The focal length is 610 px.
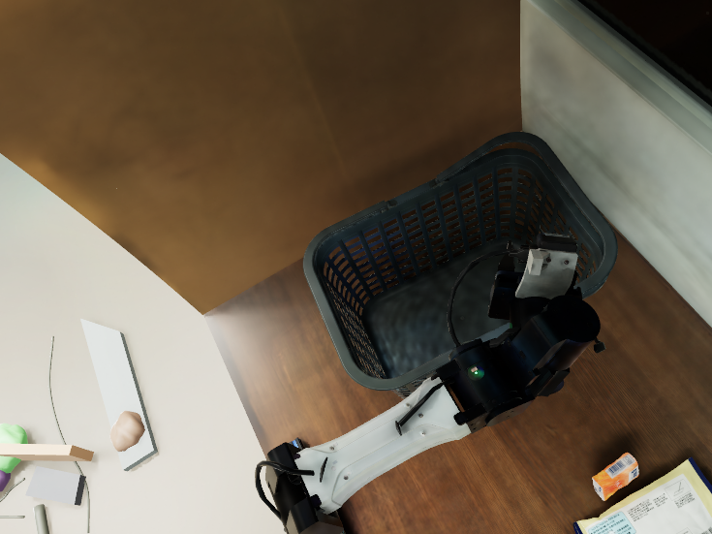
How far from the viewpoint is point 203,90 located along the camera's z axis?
0.894m

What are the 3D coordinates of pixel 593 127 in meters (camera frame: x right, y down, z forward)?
(0.419, -0.246, 1.070)

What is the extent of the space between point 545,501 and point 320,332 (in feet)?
1.703

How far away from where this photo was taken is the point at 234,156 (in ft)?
3.378

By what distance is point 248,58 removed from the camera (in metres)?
0.886

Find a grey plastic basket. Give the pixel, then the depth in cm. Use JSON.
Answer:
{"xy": [410, 339], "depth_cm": 115.8}

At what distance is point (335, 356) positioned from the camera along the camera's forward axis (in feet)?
3.963

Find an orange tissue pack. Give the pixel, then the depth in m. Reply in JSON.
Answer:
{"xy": [617, 472], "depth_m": 0.953}

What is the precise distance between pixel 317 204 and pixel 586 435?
0.656 metres

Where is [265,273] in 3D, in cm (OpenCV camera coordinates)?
(-19.5, 1.5, 131.6)

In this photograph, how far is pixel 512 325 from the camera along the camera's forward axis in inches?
27.82

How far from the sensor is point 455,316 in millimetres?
1159

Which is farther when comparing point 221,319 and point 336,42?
point 221,319

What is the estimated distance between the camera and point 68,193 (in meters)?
0.925

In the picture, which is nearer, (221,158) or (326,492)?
(326,492)

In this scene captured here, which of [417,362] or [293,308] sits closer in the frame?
[417,362]

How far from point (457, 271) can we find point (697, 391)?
46.2 cm

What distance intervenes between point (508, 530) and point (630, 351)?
380 millimetres

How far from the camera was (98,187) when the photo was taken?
0.944 m
